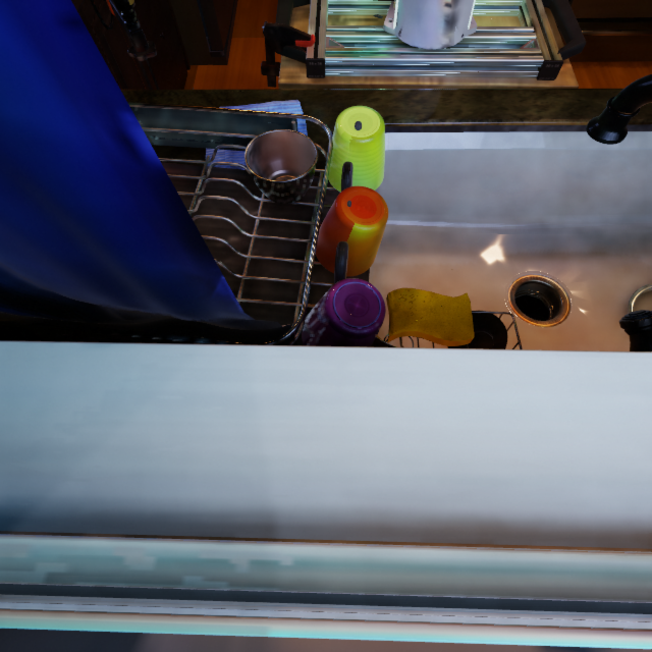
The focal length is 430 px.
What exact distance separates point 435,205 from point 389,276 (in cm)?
16.9

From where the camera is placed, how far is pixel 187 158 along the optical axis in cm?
67.6

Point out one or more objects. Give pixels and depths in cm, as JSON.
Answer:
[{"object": "faucet spout", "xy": [599, 125], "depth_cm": 40.0}, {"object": "bowl", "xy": [279, 151], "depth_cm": 56.4}, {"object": "yellow sponge", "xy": [455, 312], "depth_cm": 60.6}, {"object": "sink drain", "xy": [541, 299], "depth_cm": 85.8}]

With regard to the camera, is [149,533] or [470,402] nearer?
[149,533]

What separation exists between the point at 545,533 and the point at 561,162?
750mm

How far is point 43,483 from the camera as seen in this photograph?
0.637 ft

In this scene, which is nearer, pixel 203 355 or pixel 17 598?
pixel 17 598

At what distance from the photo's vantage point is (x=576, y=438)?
7.88 inches

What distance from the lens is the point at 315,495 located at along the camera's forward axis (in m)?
0.190

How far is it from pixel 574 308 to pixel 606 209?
21.5 centimetres

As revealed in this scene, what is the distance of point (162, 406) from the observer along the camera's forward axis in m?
0.209

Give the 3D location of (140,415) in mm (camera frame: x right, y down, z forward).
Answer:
(-90, 43, 208)

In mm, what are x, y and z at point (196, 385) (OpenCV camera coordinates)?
(-65, 30, 214)

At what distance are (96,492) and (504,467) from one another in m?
0.184

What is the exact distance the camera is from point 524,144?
0.727m

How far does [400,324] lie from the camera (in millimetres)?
597

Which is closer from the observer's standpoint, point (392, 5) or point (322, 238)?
point (322, 238)

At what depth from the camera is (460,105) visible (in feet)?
2.367
